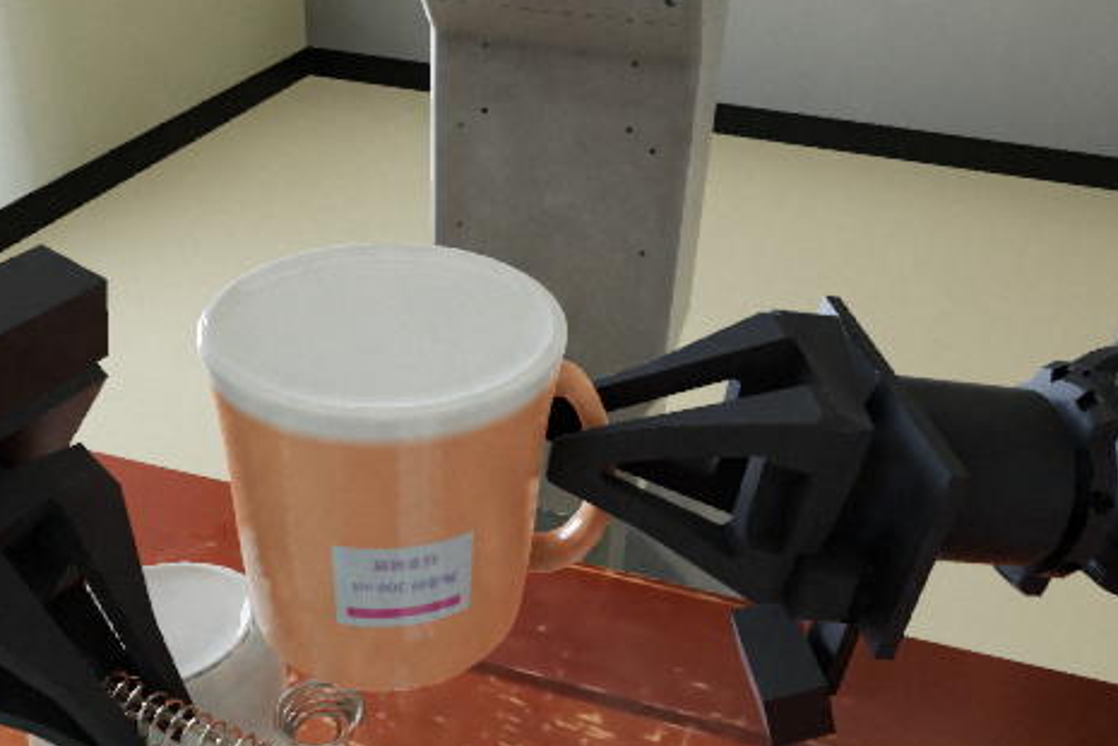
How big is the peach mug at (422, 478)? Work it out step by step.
Physical size ~ 12.9 cm
Edges: (372, 243), (463, 671)
Size in pixels = sqrt((463 - 372)**2 + (671 - 243)**2) = 438 px
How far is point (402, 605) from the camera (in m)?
0.29
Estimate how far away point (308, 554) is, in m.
0.28
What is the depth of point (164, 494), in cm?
63.7
